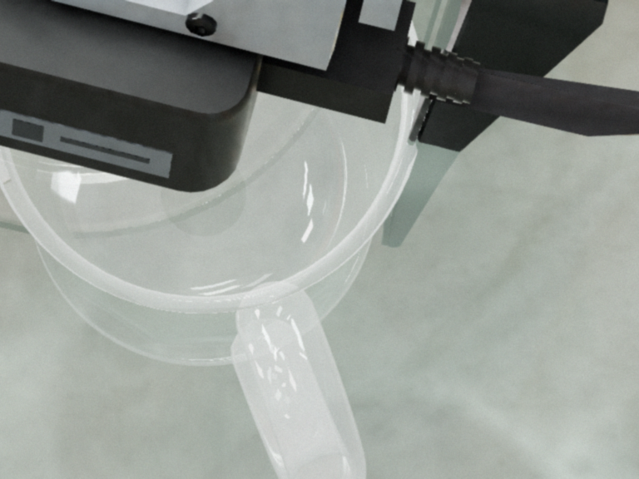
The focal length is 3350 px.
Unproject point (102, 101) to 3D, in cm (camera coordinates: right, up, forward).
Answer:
(-3.0, 1.9, 46.3)

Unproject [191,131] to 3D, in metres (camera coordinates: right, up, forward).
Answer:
(-0.018, 0.015, 0.465)

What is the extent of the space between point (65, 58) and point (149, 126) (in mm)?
15

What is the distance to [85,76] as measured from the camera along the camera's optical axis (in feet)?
1.52

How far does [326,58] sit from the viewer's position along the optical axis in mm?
462

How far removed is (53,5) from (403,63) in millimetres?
50

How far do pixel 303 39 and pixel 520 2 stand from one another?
72mm

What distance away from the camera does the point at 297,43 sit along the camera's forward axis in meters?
0.46

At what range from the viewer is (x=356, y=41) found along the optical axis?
474 millimetres

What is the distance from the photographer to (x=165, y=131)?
46.7 centimetres

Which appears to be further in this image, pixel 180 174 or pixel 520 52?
pixel 520 52

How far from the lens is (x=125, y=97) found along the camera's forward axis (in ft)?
1.52

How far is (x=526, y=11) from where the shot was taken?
1.715ft

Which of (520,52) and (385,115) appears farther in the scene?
(520,52)

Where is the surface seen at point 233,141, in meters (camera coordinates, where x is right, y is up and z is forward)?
(-0.012, 0.014, 0.471)

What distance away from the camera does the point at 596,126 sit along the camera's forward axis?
0.48 metres

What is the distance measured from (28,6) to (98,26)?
10 mm

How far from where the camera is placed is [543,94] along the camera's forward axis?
0.48m

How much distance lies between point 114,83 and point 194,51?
12 millimetres
